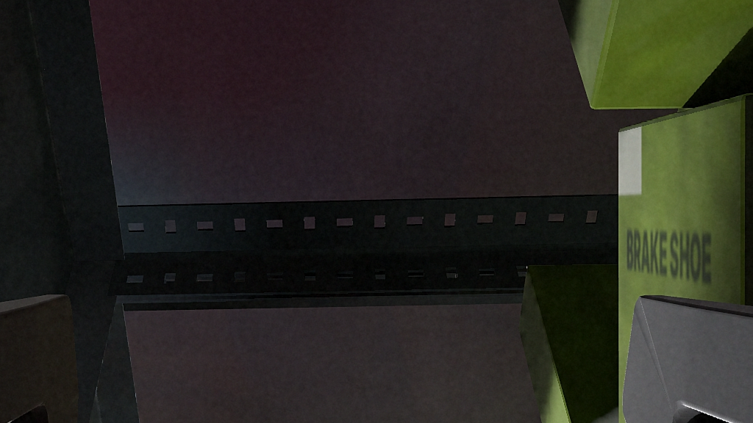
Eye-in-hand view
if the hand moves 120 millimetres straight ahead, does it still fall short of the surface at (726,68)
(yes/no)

yes

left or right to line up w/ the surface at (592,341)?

right

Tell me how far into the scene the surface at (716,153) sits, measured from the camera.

316 millimetres

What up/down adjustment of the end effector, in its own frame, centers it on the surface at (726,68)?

down by 20 millimetres

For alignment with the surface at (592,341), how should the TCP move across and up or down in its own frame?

right by 135 millimetres; down by 173 millimetres

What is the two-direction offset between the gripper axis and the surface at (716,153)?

right by 119 millimetres; down by 38 millimetres

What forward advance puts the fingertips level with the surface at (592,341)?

339 millimetres

